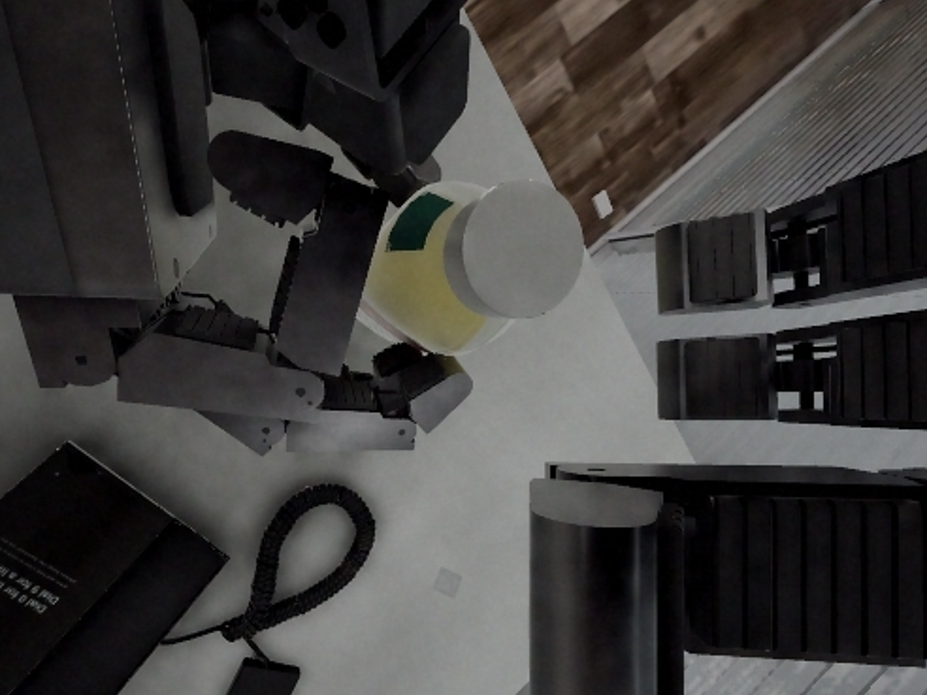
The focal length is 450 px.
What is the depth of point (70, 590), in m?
0.244
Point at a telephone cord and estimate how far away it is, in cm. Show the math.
Pixel: (353, 503)
Edges: (229, 642), (358, 495)
Apparent span = sqrt((358 - 229)^2 + (642 - 495)^2) = 196 px
Physical span ≈ 13.7 cm
Distance = focal length * physical span / apparent span = 450 * 13.7 / 196 = 31.5 cm
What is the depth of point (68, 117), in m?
0.084
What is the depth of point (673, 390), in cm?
12.5
